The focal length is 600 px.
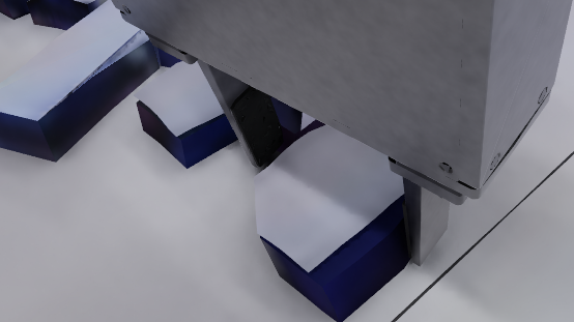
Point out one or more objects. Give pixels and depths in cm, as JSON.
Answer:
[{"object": "thick elongated block", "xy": [93, 75], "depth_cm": 35.7}]

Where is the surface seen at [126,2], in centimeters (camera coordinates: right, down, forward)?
(-6.3, -6.2, 23.2)

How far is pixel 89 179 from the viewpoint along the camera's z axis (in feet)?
1.067

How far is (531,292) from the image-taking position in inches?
10.37

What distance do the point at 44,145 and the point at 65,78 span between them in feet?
0.146

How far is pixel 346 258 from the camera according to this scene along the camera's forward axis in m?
0.254

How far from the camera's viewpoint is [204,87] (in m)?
0.341

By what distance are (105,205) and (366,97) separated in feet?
0.626

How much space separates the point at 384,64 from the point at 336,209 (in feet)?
0.428

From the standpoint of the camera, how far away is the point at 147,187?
31.9 cm

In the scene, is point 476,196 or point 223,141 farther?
point 223,141

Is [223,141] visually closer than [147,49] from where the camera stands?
Yes

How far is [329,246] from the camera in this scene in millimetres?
256

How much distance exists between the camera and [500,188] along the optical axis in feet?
1.008

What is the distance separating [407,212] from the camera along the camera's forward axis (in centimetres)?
23.4

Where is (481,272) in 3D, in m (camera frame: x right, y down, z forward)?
(0.088, 0.050, 0.272)

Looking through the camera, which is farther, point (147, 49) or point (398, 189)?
point (147, 49)

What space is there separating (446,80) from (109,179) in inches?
9.15
